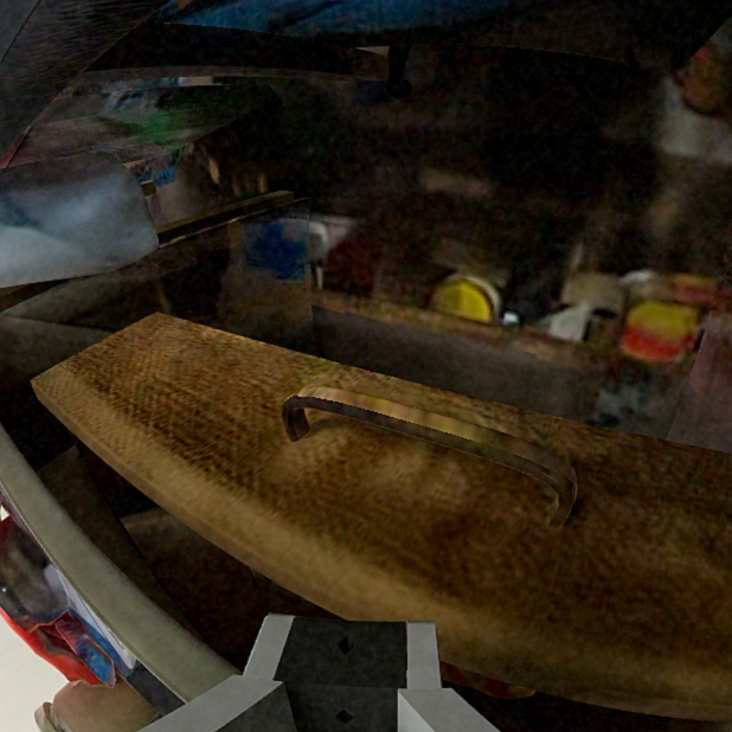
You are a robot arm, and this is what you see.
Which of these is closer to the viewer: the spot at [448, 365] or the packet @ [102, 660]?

the packet @ [102, 660]

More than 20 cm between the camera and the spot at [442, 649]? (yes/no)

no

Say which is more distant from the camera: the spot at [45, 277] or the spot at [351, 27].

the spot at [45, 277]

